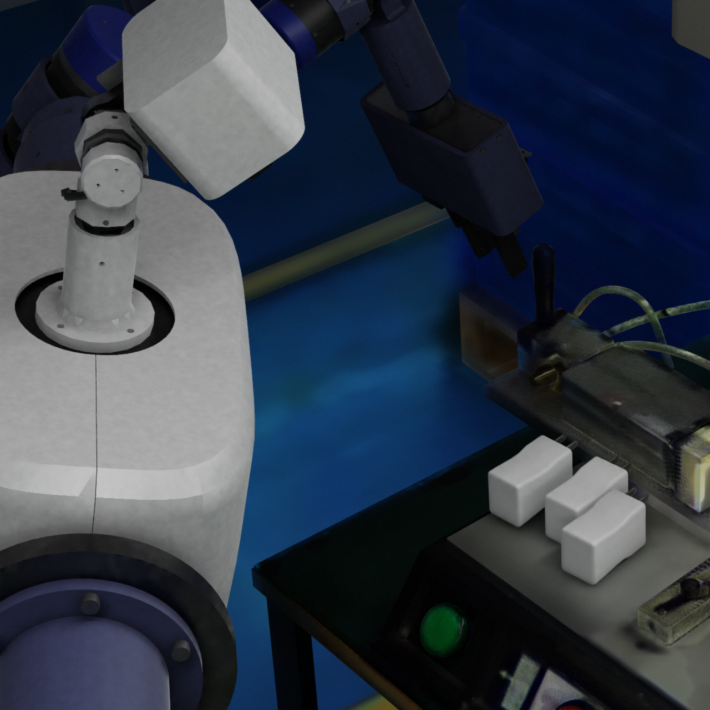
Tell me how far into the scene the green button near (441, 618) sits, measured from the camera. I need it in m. 2.00 m
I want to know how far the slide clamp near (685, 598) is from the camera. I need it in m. 1.91 m
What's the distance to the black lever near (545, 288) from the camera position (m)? 2.14 m
